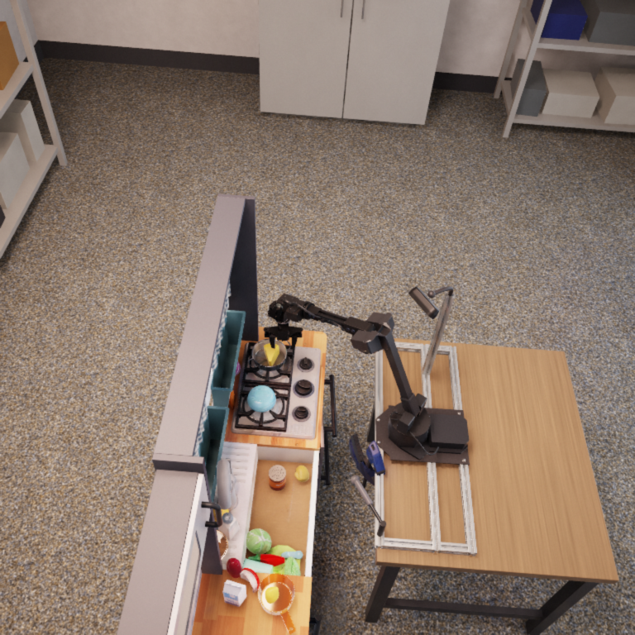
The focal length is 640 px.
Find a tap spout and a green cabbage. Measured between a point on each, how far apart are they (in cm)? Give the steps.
Tap spout: pixel (224, 502), depth ≈ 134.3 cm
Green cabbage: pixel (257, 543), depth ≈ 152.6 cm
Offset in the image plane ≈ 15.9 cm
Depth offset = 152.6 - 134.3 = 18.3 cm
Distance = √(offset in the image plane² + depth offset²) = √(15.9² + 18.3²) = 24.2 cm
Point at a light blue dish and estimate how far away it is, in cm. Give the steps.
Position in the image: (264, 393)
Edge pixels: (247, 398), (275, 398)
Span in the image = 275 - 247 = 28 px
Physical span ≈ 7.4 cm
Distance = focal length · physical span / span in the image = 640 · 7.4 / 28 = 169.1 cm
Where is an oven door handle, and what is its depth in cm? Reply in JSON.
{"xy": [333, 424], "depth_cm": 176.1}
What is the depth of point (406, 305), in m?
2.698
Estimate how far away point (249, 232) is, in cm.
154.2
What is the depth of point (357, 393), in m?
2.399
